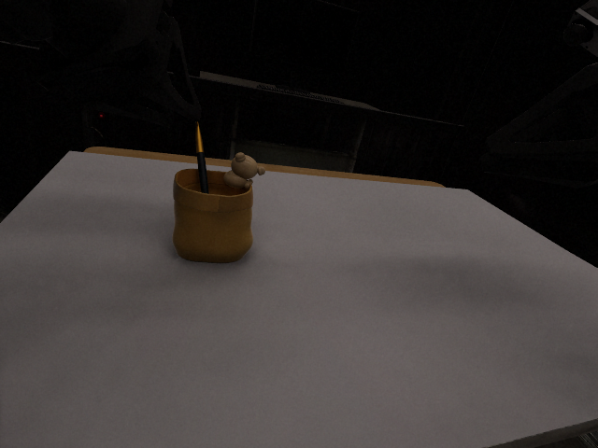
Input: Which one is farther, camera-wise: the surface at (302, 61) or the mustard yellow holder at (204, 223)?
Output: The surface at (302, 61)
Input: depth from camera for the makeup brush at (201, 171)
Output: Approx. 0.33 meters
Input: Distance to the surface at (0, 166) exceeds distance to the surface at (36, 34) by how much?
Output: Approx. 1.18 meters
Input: is the camera less than 2 meters away from the surface at (15, 151)
True or false?
Output: True
Input: Is the surface at (587, 125) or the surface at (12, 125) the nearer one?
Output: The surface at (587, 125)
Input: I'd like the distance from the camera to the surface at (315, 24).
Output: Approx. 1.66 meters
Input: Kindly provide the distance between the surface at (12, 125) and the surface at (302, 61).
Output: Approx. 1.33 meters
Input: If I drew a straight line from the makeup brush at (201, 171) to the mustard yellow holder at (204, 223), how long would it be?
Output: Approx. 0.06 meters
